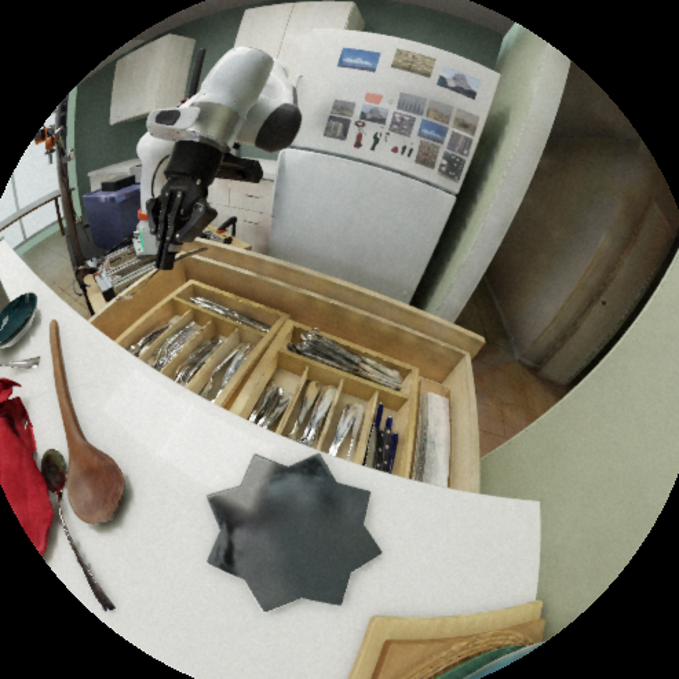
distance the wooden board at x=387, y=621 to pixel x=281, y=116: 59.8 centimetres.
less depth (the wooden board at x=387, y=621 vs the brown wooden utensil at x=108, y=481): The wooden board.
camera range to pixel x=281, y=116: 27.7 centimetres.
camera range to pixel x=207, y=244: 52.4 centimetres.
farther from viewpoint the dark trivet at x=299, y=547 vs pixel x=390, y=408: Pixel x=390, y=408.
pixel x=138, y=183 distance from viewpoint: 62.7 centimetres.
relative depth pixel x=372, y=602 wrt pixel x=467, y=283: -77.1 centimetres.
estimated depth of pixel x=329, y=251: 110.4 centimetres.
